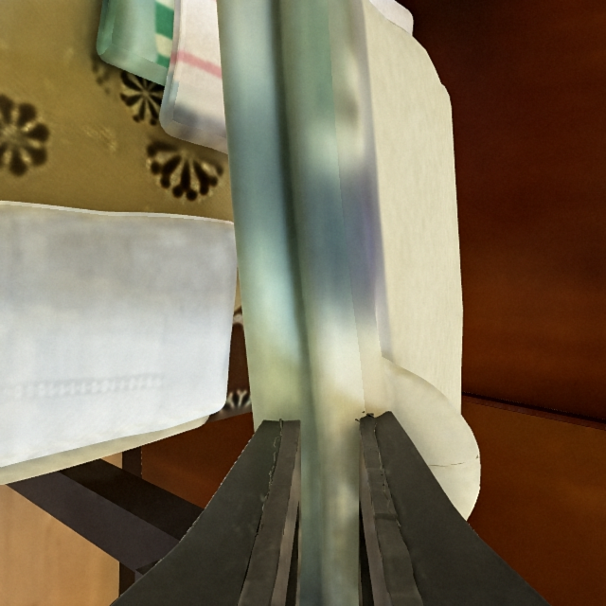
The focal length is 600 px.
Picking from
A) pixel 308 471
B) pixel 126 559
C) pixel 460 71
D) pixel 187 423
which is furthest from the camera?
pixel 126 559

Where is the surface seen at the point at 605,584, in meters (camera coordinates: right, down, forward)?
(0.230, 0.214, 0.453)

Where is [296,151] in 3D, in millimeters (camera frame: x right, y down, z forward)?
(-1, -23, 88)

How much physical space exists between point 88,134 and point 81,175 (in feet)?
0.08

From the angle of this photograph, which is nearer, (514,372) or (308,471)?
(308,471)

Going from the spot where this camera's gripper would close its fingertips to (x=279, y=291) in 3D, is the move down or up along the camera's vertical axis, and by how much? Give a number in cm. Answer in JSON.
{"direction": "up", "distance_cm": 2.4}

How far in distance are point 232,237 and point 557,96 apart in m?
0.30

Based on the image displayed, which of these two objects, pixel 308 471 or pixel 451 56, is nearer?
pixel 308 471

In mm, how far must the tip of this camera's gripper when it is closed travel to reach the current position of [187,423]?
320

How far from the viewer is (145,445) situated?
32.46 inches

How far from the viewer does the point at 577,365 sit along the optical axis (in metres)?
0.48

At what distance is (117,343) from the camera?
325 millimetres

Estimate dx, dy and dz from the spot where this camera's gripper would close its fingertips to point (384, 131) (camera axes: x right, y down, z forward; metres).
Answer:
(0.011, -0.054, 0.014)

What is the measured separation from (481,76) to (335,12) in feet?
1.59

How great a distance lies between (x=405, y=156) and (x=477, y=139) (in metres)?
0.44

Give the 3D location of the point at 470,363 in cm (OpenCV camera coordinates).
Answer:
(15.0, 5.4, 53.5)

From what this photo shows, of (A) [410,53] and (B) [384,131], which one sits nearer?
(B) [384,131]

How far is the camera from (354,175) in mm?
91

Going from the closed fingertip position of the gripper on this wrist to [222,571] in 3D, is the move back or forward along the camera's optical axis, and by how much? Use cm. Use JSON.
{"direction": "back", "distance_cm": 4.2}

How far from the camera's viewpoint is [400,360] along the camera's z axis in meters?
0.11

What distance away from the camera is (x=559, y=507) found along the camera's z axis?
0.47 metres

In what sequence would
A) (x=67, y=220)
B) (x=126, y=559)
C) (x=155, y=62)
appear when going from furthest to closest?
(x=126, y=559) > (x=155, y=62) > (x=67, y=220)

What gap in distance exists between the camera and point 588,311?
0.47 metres

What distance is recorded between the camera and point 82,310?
30.9 centimetres

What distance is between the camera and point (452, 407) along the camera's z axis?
0.314 ft

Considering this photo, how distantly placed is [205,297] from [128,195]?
3.42 inches

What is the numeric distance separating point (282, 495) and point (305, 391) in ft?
0.08
